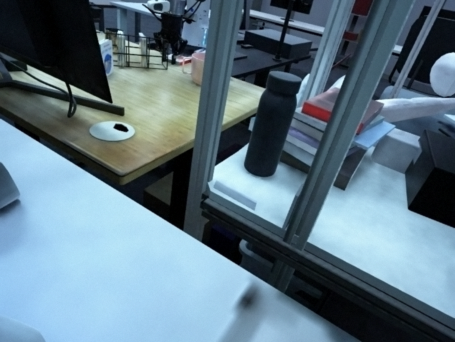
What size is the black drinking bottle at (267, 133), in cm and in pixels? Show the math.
True size: about 23.1 cm
Edges: (255, 175), (287, 73)
Apparent size = sqrt((287 - 255)^2 + (175 - 73)^2) = 107 px
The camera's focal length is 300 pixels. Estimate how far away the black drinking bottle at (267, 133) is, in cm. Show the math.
Distance from the camera = focal length * true size / apparent size = 300 * 23.1 / 107 = 64.8 cm
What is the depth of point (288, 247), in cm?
54.5
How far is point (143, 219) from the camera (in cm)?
33.1
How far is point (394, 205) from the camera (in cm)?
69.2
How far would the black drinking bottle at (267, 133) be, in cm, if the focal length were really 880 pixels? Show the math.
Distance from the camera = focal length * true size / apparent size = 880 * 23.1 / 107 = 190.0 cm
